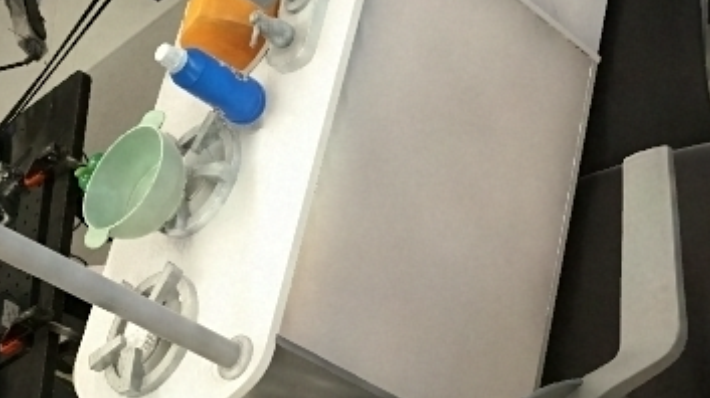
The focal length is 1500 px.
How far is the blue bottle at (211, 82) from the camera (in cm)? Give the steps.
Actual size ≈ 9.6 cm
Endpoints: (184, 66), (263, 112)
Size in the image = √((263 - 184)² + (112 - 66)²) = 91 px
Depth = focal length · actual size / size in the image = 1500 · 9.6 / 91 = 158.2 cm
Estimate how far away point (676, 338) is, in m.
1.32
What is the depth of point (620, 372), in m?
1.34
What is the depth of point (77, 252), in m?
3.54
